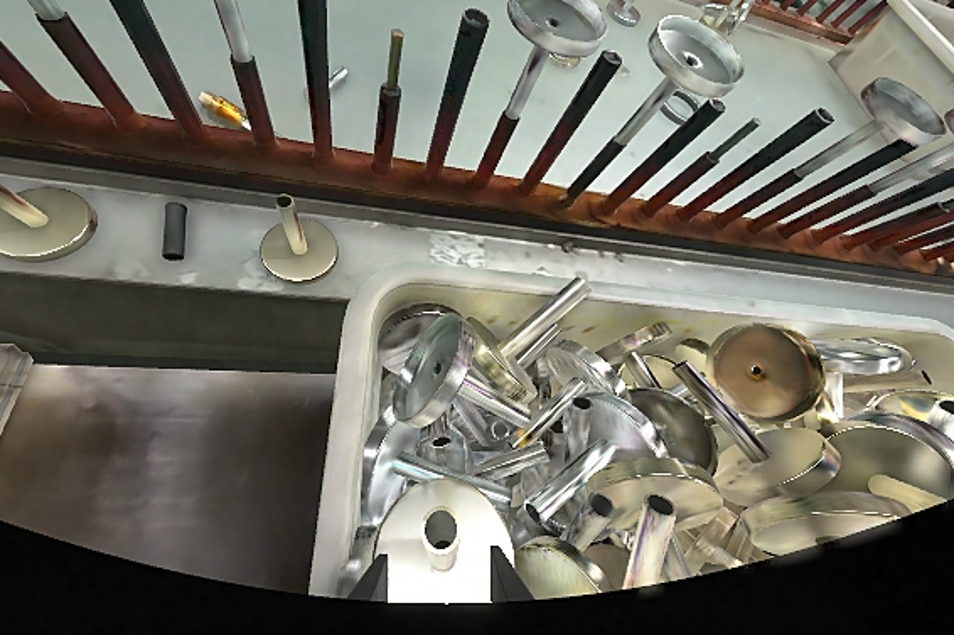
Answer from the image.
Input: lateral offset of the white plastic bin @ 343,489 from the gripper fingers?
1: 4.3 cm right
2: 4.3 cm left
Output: 2
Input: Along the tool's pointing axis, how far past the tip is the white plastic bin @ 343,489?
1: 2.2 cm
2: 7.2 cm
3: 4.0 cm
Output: 3
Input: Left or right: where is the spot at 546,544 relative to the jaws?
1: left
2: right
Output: 2
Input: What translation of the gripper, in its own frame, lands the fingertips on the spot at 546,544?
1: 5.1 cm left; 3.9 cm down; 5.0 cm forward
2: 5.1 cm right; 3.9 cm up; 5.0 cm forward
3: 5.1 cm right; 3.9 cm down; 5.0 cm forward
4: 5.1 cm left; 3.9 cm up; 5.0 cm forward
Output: 3
